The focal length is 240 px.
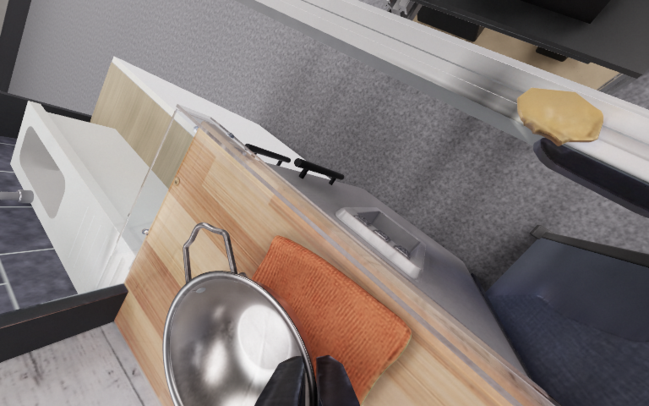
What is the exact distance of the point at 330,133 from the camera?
81.5 cm

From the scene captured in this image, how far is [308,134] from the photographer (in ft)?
2.79

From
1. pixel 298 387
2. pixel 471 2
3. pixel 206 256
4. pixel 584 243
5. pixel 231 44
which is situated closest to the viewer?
pixel 298 387

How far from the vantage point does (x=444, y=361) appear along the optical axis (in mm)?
131

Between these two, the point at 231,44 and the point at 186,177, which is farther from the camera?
the point at 231,44

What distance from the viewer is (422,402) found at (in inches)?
5.34

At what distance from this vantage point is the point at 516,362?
0.21 meters

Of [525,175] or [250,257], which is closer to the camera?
[250,257]

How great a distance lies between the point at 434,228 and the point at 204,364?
0.66 m

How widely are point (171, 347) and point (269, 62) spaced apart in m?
1.02

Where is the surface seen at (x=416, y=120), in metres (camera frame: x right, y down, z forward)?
(0.271, -0.243, 0.703)

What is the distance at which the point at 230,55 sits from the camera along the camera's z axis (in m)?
1.01

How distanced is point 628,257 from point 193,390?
51.6 cm

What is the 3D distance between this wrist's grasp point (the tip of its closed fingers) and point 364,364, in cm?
4.1

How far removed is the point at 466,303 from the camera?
0.939 feet

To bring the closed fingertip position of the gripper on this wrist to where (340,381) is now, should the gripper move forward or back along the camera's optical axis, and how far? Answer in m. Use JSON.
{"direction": "back", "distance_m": 0.019}

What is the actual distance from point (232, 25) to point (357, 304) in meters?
1.26

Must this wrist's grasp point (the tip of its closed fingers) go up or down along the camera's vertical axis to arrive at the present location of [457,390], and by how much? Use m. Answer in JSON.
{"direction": "down", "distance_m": 0.019}

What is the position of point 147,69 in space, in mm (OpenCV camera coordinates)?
(-932, -701, 1254)

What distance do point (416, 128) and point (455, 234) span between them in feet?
1.06

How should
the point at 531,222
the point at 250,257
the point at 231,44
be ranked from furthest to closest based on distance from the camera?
the point at 231,44 → the point at 531,222 → the point at 250,257

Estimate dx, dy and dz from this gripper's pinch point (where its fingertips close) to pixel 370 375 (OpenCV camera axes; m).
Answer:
(0.032, 0.017, 0.025)

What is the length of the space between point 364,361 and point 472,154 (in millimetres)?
668

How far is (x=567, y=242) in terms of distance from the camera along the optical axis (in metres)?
0.46

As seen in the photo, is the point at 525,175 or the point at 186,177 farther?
the point at 525,175

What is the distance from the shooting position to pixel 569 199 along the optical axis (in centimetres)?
56.0

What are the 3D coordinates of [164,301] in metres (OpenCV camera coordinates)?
(-0.156, 0.096, 0.231)
